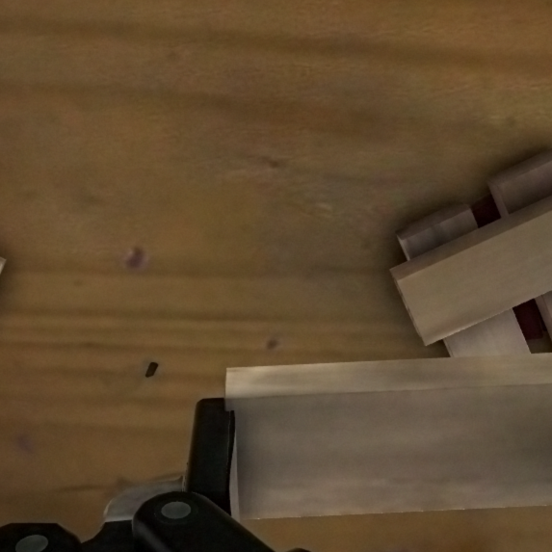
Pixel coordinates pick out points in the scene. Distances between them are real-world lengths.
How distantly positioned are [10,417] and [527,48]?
0.221 m

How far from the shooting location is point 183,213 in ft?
0.969

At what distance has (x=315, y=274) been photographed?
302 mm

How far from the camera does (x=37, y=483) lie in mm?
320

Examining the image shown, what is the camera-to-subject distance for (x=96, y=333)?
30.6 cm

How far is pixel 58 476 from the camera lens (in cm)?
32.0

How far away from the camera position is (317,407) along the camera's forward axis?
15.0cm

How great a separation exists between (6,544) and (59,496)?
0.735ft

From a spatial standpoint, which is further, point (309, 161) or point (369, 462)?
point (309, 161)

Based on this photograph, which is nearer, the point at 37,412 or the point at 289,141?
the point at 289,141

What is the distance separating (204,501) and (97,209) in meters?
0.193

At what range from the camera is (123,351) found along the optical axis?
0.308 metres

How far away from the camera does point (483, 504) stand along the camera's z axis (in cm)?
15.7

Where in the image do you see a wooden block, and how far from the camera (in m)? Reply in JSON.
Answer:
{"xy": [442, 423], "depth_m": 0.152}

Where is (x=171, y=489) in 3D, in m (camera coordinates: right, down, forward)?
(-0.016, 0.033, 0.130)

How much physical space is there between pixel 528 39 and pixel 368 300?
0.330 ft

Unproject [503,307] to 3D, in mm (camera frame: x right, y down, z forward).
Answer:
(73, 10, 275)

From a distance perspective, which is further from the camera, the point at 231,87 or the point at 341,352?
the point at 341,352
